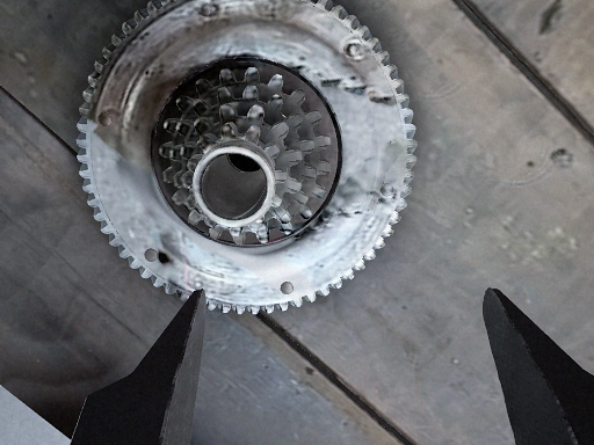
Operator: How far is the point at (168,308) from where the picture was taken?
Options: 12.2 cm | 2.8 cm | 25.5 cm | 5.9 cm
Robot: 25.5 cm
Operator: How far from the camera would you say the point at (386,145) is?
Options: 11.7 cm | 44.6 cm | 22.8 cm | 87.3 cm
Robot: 22.8 cm
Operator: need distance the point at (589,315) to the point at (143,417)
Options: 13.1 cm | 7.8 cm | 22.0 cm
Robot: 22.0 cm
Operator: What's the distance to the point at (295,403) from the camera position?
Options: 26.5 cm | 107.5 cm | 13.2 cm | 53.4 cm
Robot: 26.5 cm
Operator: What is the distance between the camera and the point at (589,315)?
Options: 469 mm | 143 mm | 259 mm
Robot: 259 mm
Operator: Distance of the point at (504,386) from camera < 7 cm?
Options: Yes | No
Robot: No
